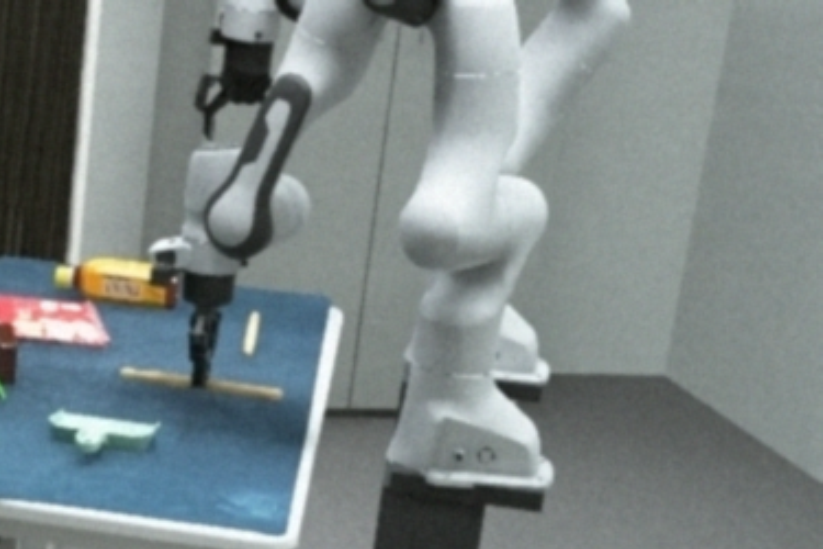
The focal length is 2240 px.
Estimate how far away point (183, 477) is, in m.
2.954
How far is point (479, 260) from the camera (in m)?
2.883
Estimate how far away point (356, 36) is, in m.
2.928
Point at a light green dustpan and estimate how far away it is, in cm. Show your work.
Position in the image: (71, 424)
Opposite edges: (52, 428), (149, 441)
Size in pixels = √((149 - 52)² + (441 - 428)²) = 98 px
Actual size ≈ 13.2 cm
Distance from the camera = focal length × actual size / size in pixels = 2240 × 13.2 / 98 = 301.7 cm
